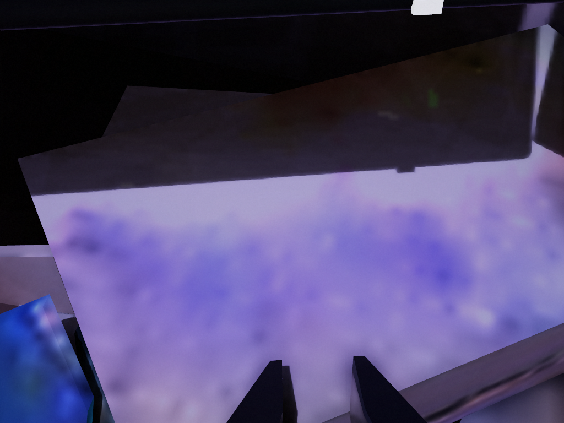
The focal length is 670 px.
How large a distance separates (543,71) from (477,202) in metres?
0.050

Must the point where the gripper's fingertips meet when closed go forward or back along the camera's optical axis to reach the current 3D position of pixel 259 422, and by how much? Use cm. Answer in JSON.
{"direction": "back", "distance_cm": 2.0}

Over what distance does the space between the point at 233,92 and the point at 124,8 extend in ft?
0.410

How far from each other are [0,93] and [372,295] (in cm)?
18.6

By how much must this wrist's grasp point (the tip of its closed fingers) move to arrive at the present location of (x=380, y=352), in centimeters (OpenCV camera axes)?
(1.1, -0.4, 0.8)

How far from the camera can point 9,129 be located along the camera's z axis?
23.6 cm

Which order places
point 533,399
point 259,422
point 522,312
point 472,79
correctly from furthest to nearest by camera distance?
point 472,79 > point 533,399 > point 522,312 > point 259,422

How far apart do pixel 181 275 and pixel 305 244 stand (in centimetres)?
2.4

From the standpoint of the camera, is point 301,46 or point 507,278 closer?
point 507,278

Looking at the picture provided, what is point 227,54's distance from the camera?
272mm

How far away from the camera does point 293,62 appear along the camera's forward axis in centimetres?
26.6

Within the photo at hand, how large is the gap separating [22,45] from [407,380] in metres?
0.222

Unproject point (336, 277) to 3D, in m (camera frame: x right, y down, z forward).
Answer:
(0.010, 0.012, 0.122)

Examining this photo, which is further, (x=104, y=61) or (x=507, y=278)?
(x=104, y=61)

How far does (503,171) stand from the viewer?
0.141 m

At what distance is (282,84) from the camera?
0.253 meters

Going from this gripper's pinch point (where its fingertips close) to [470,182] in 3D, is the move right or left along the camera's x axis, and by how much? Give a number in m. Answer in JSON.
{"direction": "right", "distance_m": 0.034}

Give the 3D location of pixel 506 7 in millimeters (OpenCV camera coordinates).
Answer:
(75, -68, 222)

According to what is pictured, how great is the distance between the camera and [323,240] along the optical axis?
128 millimetres

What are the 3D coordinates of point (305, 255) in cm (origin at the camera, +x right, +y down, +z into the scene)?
(0.4, 0.8, 12.5)

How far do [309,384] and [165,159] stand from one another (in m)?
0.058

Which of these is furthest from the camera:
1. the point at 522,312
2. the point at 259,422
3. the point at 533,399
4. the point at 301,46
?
the point at 301,46

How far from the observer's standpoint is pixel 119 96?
0.814ft

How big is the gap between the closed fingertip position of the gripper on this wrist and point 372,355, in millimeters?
13

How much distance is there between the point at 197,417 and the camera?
0.105 meters

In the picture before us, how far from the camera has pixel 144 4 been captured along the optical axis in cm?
7.7
